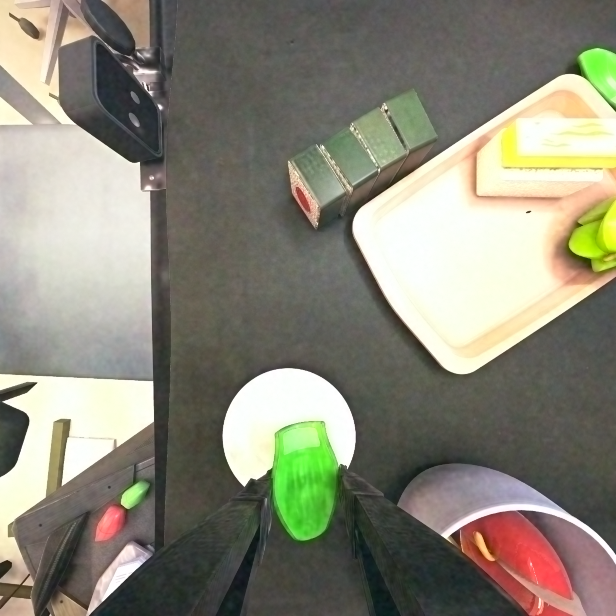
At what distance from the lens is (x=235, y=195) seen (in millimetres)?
163

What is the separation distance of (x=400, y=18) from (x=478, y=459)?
0.37m

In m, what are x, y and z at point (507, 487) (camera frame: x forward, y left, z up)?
(0.114, -0.115, -0.104)

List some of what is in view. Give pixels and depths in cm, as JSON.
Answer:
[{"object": "dark green segmented block", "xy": [316, 177], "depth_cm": 12.4}, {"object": "green toy vegetable", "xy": [314, 500], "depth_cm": 10.3}, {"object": "red toy food", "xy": [493, 534], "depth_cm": 12.1}, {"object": "dark zip pouch", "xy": [51, 560], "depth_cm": 31.5}]

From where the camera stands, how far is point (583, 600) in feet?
0.39

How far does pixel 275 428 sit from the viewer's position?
15.5 cm

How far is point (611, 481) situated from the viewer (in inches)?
6.13

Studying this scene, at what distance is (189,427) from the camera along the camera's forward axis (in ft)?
0.52

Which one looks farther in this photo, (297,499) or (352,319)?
(352,319)

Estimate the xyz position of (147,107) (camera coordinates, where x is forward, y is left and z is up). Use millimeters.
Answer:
(148, 120, 151)

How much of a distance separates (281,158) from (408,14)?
163mm

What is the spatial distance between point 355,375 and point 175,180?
0.715ft

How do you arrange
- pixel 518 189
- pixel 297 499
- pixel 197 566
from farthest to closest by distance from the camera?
pixel 518 189 > pixel 297 499 > pixel 197 566

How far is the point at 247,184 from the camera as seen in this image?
16.3 centimetres

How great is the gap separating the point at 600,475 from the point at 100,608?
306 millimetres

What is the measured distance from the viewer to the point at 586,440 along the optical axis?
0.514 feet

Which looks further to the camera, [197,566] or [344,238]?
[344,238]

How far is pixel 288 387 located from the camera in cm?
15.3
